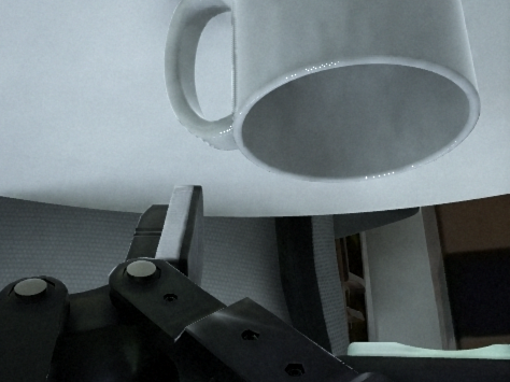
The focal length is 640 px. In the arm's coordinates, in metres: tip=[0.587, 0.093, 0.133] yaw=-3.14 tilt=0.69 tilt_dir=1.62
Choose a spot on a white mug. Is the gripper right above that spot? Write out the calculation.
White mug: pixel (381, 73)
Spot straight below the gripper: above the picture
Gap right in the picture ~ 0.026 m
Gap up in the picture ~ -0.064 m
Picture right, in the arm's axes = (cos(yaw), sin(yaw)) = (cos(-3.14), sin(-3.14)) = (-1.000, -0.002)
Picture up, in the arm's axes = (-sin(yaw), cos(yaw)) = (0.002, -1.000)
Move = gap right * picture right + gap up * picture up = 0.026 * (-1.000, -0.002) + (-0.064) * (0.002, -1.000) = (-0.026, 0.064) m
Goal = tip + move = (0.587, 0.093) + (-0.026, 0.064) = (0.561, 0.157) m
Distance to move = sqrt((-0.026)**2 + 0.064**2) = 0.069 m
Lined up (within 0.02 m)? 0.069 >= 0.02, so no
